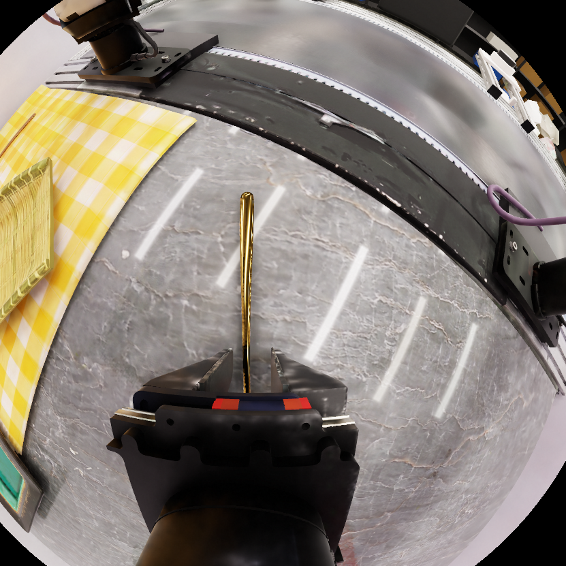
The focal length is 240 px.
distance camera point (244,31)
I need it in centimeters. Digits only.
22.2

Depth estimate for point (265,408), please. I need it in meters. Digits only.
0.067

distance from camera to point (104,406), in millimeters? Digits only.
140

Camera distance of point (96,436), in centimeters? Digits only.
13.4

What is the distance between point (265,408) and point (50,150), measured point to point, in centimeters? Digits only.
35.7

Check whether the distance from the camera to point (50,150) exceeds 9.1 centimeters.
Yes.

